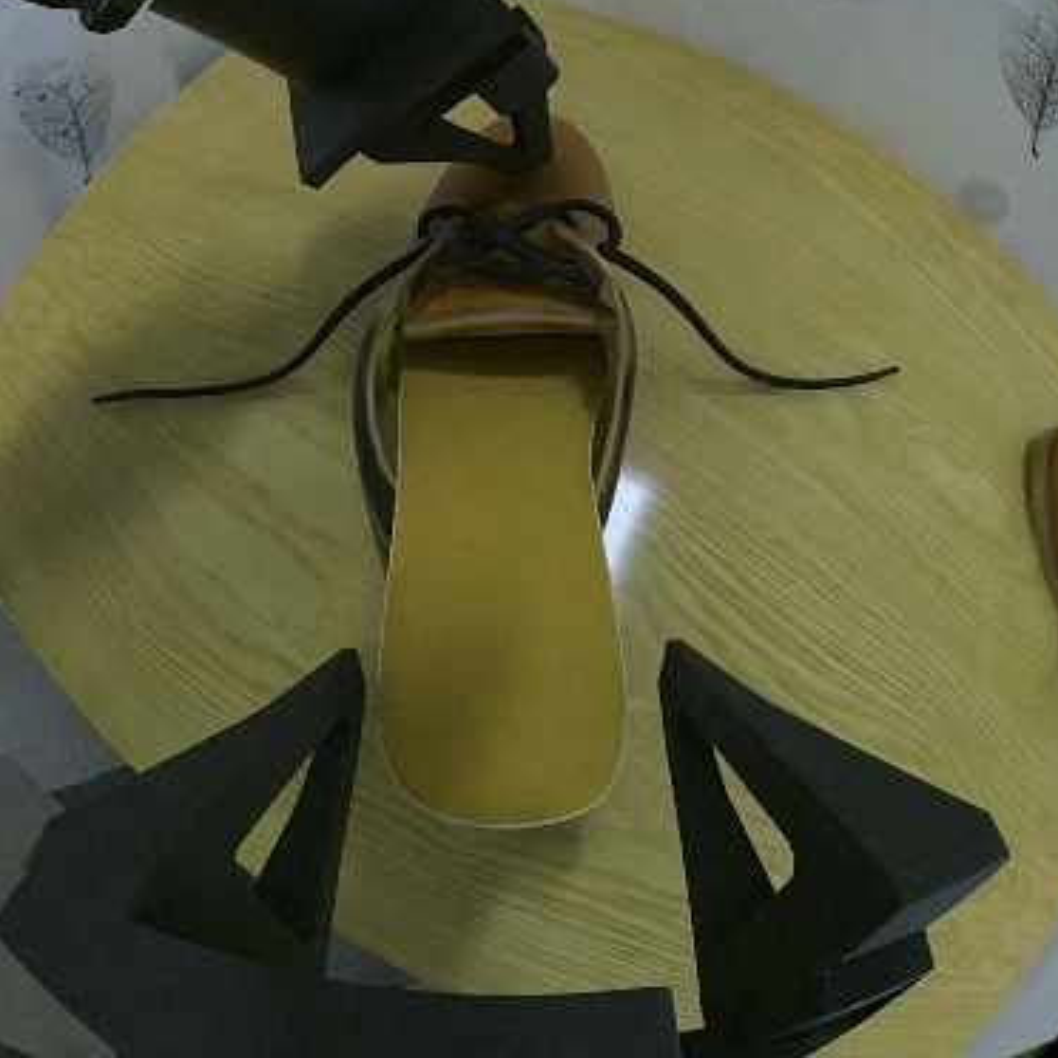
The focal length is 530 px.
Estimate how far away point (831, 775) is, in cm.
5.0
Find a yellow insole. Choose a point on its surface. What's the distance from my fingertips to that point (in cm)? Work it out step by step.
Where the fingertips would meet: pixel (509, 670), depth ≈ 11.0 cm
Yellow insole: pixel (521, 541), depth ≈ 12.8 cm
Forward = object depth − fingertip depth = 12.8 − 11.0 = 1.8 cm
Right of the fingertips ≈ 0.3 cm
Down from the fingertips ≈ -2.7 cm
Total distance = √(forward² + right² + down²) = √(1.8² + 0.3² + (-2.7)²) = 3.3 cm
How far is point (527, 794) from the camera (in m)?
0.087
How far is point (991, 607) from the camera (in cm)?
20.2
